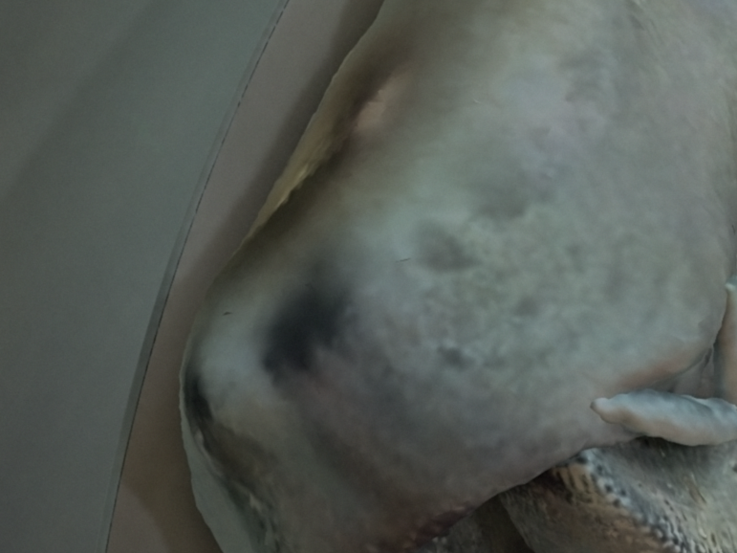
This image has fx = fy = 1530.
How far off is the spot at (562, 435) from whoever took this picture?
~259 millimeters
How far is the crumpled cloth towel @ (691, 319) from where the picture was taken?
~262 millimeters
Judging by depth only, is the spot at (321, 155) nearer to the viewer than the spot at (52, 56)?
yep
I want the depth gap: how far behind the spot at (486, 547) is the spot at (47, 220)?
~550 millimeters
Let me check the distance from the crumpled cloth towel @ (691, 319) to the spot at (52, 56).
~551 millimeters
Along the viewing direction, how far away is the spot at (239, 417)?
~288 millimeters
Distance from the spot at (47, 220) to the spot at (562, 435)?
~630 millimeters
